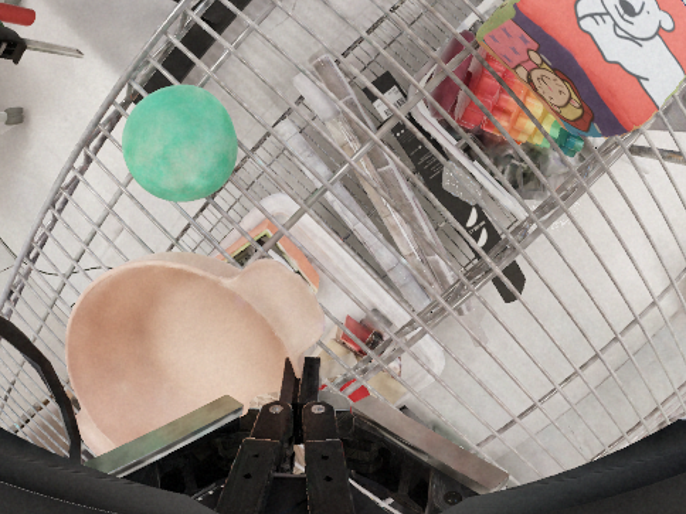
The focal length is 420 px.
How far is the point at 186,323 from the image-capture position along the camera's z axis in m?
0.217

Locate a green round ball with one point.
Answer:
(179,138)

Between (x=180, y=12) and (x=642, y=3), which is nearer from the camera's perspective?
(x=642, y=3)

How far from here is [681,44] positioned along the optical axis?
0.441ft

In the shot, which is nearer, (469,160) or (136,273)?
(136,273)

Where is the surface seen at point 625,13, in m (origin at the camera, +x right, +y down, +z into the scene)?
(0.125, -0.106, 0.135)

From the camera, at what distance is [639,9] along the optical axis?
0.133 m

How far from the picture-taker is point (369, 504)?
0.104 metres

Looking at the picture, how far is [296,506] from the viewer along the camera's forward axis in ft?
0.338

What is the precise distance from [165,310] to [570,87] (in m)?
0.234

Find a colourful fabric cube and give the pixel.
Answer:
[586,54]

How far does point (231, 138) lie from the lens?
0.216 metres

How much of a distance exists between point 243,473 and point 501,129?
0.223m

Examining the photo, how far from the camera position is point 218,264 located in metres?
0.173

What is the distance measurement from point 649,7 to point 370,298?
2.009 feet

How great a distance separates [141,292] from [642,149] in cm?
82.6

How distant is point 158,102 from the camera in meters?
0.192

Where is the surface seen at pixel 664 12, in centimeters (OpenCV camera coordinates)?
(14.8, -11.2, 13.2)

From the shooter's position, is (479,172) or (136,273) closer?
(136,273)
